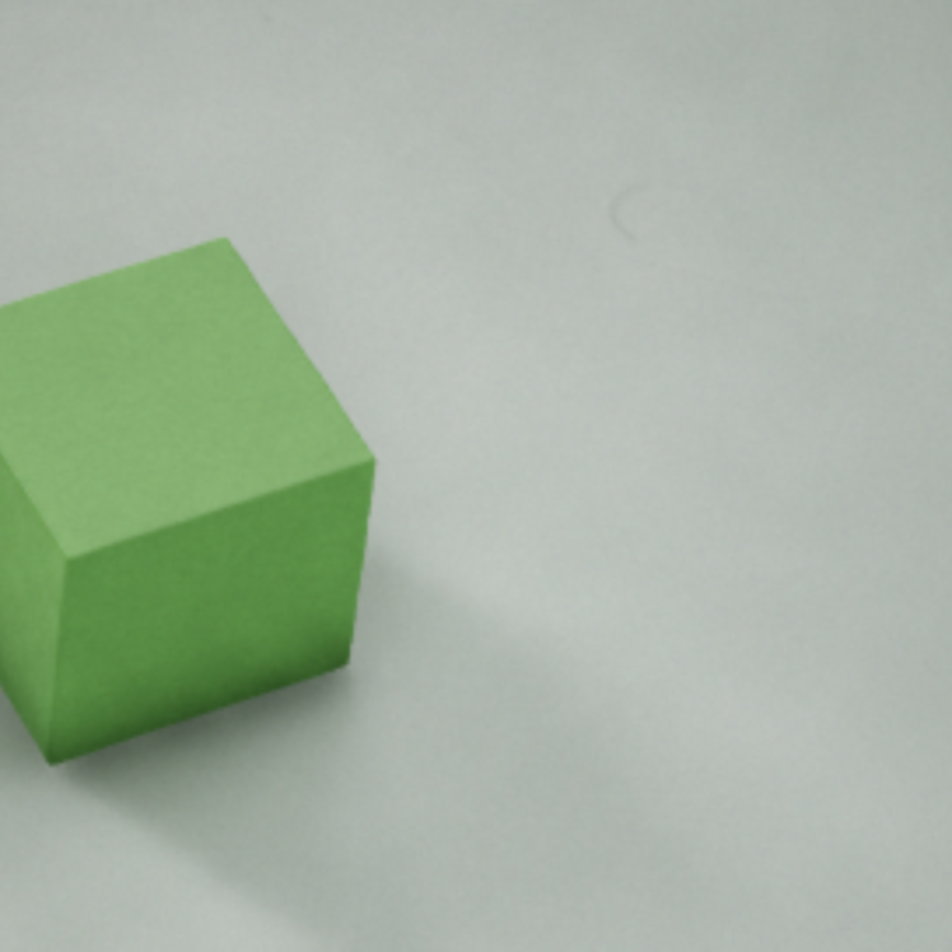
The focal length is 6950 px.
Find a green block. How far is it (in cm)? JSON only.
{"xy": [103, 551], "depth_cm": 68.5}
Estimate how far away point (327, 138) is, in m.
0.772
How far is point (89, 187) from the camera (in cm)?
76.3
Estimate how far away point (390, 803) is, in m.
0.708
